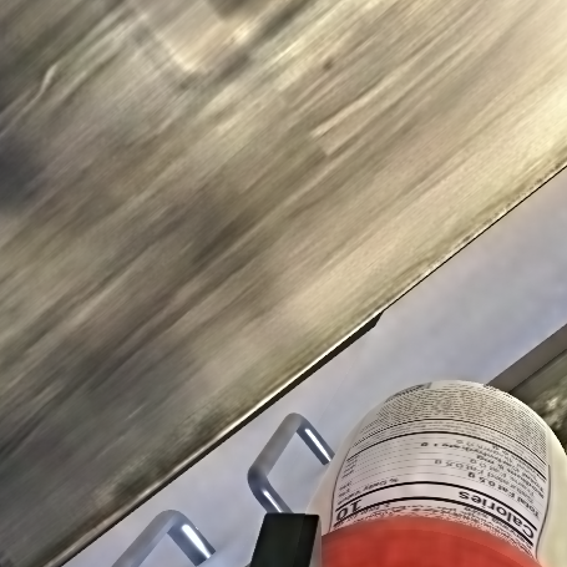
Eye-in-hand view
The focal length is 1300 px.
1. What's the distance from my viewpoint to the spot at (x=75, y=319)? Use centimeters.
132.3
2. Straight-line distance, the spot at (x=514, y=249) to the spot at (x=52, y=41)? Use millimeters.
637
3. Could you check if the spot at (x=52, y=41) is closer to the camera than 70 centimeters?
no
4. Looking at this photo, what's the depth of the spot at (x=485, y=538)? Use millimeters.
231
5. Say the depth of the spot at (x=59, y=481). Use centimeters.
135.1
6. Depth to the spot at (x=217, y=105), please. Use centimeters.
126.6
